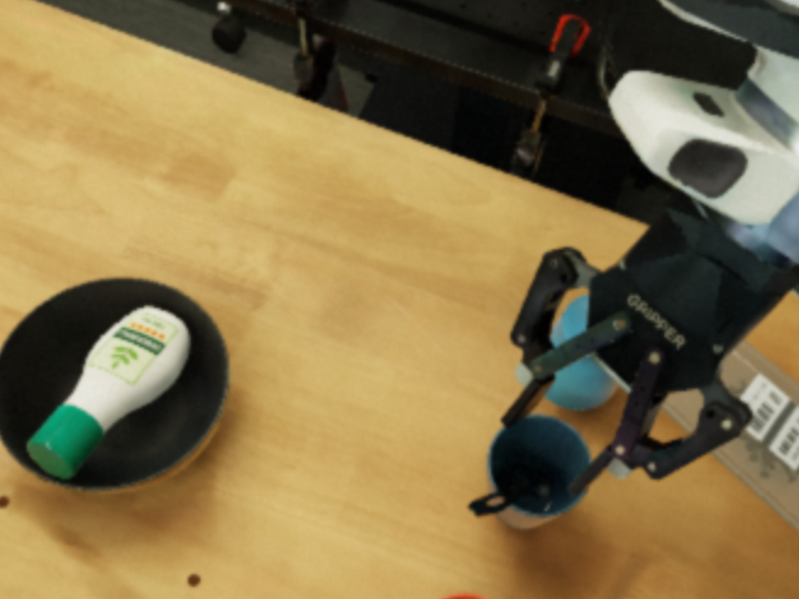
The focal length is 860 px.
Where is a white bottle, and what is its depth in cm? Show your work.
Position in the image: (130, 375)
Edges: (100, 338), (157, 395)
Size in pixels = sqrt((157 - 100)^2 + (395 - 338)^2) = 81 px
Actual size: about 6.1 cm
Distance = focal length * actual size / size in pixels = 860 * 6.1 / 81 = 64.8 cm
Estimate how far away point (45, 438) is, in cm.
58.5
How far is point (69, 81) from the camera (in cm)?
81.4
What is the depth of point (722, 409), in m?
0.433
